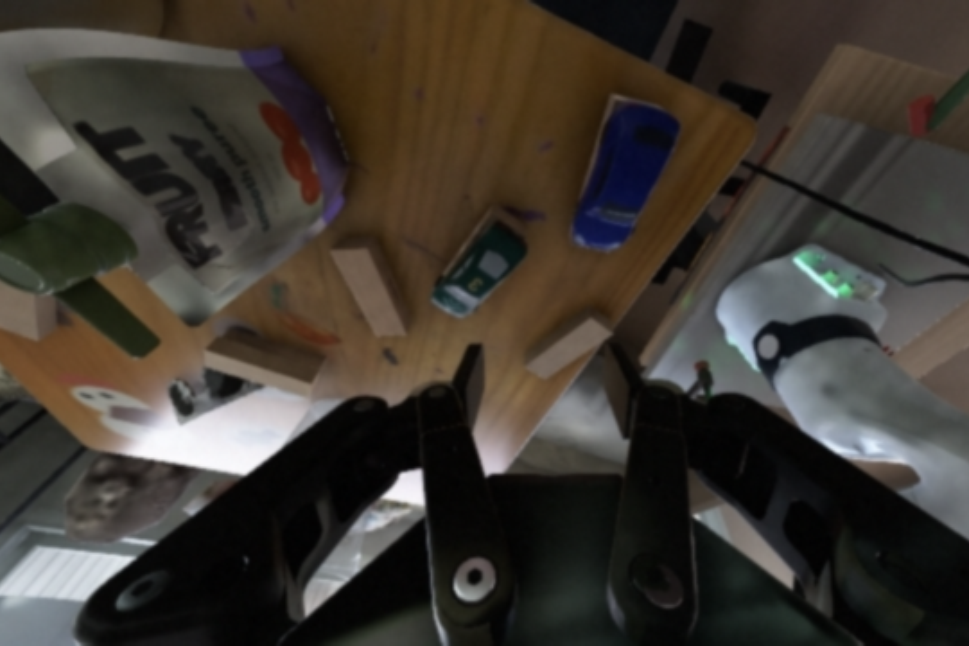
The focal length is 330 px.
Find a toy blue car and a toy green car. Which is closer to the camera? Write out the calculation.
Toy blue car: pixel (618, 192), depth ≈ 15.5 cm
Toy green car: pixel (492, 250), depth ≈ 18.3 cm
Comparison: 15.5 < 18.3
Closer: toy blue car
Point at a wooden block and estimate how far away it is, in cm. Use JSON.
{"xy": [255, 341], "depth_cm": 27.6}
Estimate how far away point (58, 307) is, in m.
0.26
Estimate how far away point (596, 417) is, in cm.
143.1
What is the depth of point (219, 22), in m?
0.15
